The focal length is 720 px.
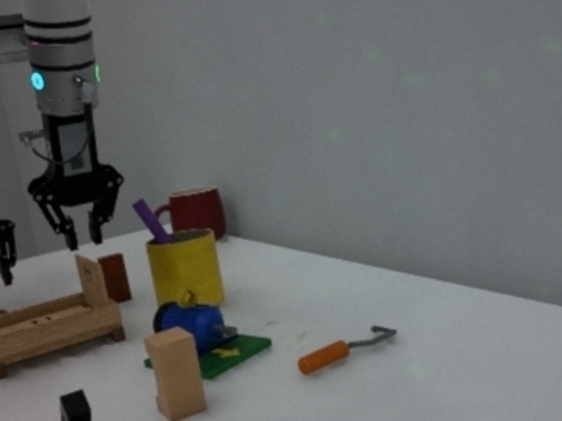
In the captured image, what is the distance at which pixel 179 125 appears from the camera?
1311mm

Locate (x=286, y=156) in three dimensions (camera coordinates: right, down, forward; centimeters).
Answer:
(0.7, -7.4, 99.8)

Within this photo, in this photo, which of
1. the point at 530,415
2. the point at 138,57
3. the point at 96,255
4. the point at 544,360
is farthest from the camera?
the point at 138,57

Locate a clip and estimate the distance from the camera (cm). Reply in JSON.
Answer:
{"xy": [72, 404], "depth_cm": 48.1}

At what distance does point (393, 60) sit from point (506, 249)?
9.07 inches

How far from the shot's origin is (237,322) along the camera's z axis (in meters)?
0.73

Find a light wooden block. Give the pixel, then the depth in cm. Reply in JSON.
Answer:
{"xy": [180, 354], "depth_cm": 51.7}

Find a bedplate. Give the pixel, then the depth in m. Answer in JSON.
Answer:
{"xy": [245, 345], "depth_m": 0.632}

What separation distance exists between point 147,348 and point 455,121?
366 millimetres

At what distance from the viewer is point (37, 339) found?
0.69 meters

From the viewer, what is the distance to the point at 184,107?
4.178ft

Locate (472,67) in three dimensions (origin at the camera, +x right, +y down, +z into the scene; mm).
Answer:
(175, -131, 663)

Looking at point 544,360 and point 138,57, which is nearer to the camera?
point 544,360

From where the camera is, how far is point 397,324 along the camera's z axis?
2.121 feet

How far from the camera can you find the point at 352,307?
0.72m

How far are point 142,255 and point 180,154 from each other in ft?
0.84

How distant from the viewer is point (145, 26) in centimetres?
134.4

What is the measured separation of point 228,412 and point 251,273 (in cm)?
40.3

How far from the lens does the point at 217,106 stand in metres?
1.15

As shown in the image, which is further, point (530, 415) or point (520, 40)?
point (520, 40)
